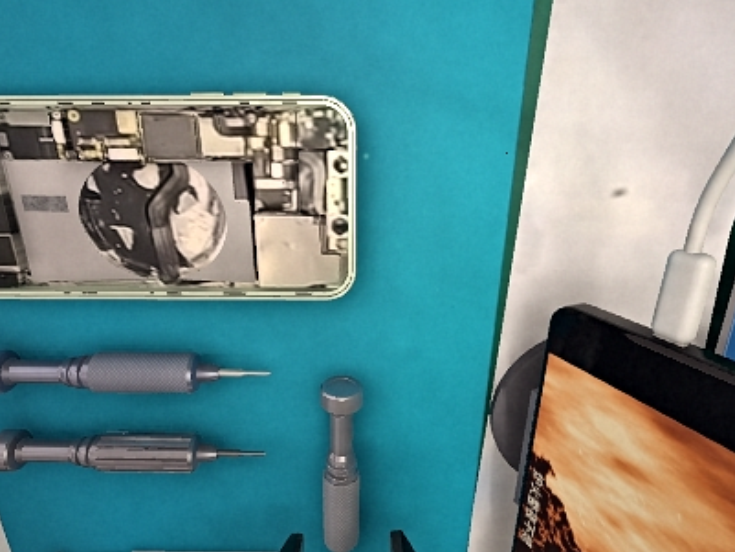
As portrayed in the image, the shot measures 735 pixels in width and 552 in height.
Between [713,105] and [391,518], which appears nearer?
[713,105]

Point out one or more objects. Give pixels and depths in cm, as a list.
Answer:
- grey screwdriver (132, 446): 18.2 cm
- charging plug (697, 274): 11.2 cm
- opened phone (252, 191): 16.1 cm
- phone stand (519, 382): 18.5 cm
- purple-grey screwdriver (143, 369): 16.9 cm

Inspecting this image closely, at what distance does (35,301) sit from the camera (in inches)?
6.88

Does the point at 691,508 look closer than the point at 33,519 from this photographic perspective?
Yes

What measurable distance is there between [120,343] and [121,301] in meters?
0.019

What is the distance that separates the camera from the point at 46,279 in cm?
17.0

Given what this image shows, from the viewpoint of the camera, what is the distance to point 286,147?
0.503 feet

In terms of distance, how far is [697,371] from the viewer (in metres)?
0.112

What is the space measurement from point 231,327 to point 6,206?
0.295 feet

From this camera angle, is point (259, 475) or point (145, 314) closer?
point (145, 314)

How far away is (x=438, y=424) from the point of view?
197 mm

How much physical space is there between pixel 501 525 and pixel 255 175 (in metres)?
0.196

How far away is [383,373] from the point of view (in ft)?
0.617

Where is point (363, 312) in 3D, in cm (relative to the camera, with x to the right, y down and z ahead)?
(-0.2, 1.5, 17.9)

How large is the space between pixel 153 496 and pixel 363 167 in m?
0.179

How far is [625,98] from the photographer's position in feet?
0.502

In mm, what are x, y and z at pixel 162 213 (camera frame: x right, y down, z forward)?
(-75, -23, 163)

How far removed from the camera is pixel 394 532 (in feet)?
0.552
